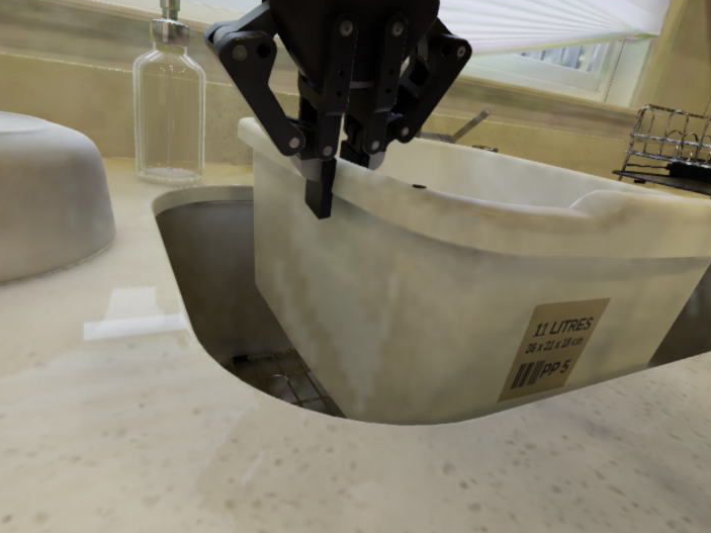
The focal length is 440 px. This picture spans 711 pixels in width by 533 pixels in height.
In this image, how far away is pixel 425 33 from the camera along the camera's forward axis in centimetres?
21.4

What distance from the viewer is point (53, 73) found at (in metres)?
0.49

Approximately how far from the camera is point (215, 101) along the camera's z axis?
0.57 meters

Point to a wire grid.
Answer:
(238,360)

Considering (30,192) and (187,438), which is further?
(30,192)

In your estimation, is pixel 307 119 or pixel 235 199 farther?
pixel 235 199

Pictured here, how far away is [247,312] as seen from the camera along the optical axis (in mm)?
571

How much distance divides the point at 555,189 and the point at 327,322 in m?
0.30

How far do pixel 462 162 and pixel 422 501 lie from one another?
48.9cm

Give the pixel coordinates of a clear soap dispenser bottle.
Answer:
[180,92]

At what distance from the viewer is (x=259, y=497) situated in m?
0.13

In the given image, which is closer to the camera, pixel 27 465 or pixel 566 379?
pixel 27 465

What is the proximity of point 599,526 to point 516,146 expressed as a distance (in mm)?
808

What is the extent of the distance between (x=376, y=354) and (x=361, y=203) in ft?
0.29

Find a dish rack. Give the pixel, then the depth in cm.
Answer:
(693,178), 78.8 cm

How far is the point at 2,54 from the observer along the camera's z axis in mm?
461

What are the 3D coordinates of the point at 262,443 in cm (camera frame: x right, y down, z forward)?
(-3.2, 6.0, 15.2)

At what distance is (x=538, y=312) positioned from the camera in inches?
9.58

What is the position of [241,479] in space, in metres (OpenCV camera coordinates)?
(-0.035, 0.066, 0.137)

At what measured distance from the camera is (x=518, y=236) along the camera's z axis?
0.592 feet
